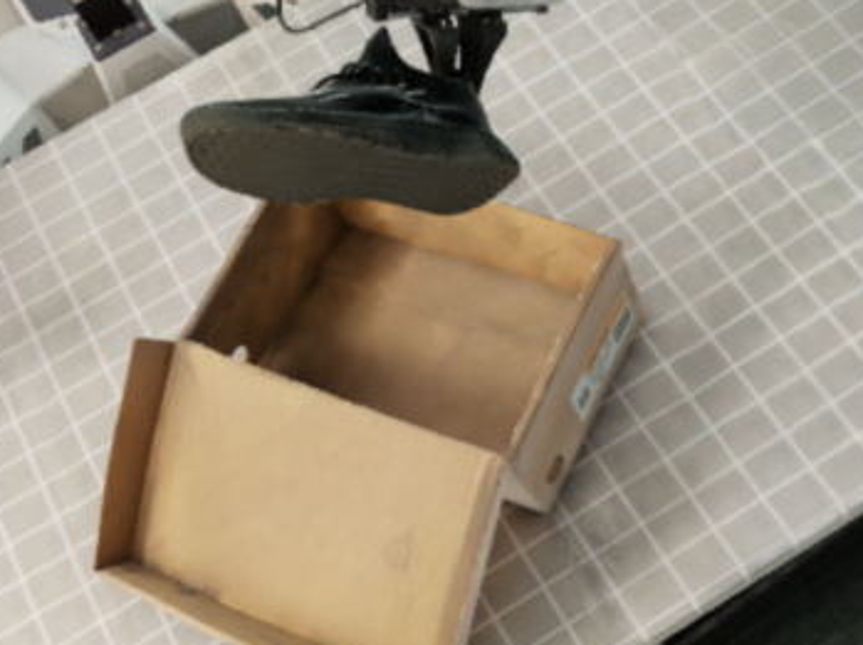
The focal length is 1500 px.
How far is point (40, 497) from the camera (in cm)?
134.2
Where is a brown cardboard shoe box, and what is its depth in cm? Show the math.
Position in the image: (295, 547)
Edge pixels: (185, 324), (550, 504)
Span in pixels = sqrt((550 - 185)**2 + (504 - 324)**2) = 407 px
Actual span ~ 34.2 cm
Distance from the camera = focal length * actual span / span in pixels = 1500 * 34.2 / 407 = 126.0 cm
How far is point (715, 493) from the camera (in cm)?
124.6
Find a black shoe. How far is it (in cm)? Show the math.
Position in the image: (384, 112)
Edge pixels: (247, 195), (477, 96)
Span in pixels = sqrt((477 - 247)**2 + (195 - 96)**2) = 250 px
Actual span ~ 19.3 cm
Distance from the camera = focal length * actual span / span in pixels = 1500 * 19.3 / 250 = 115.8 cm
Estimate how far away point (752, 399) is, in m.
1.28
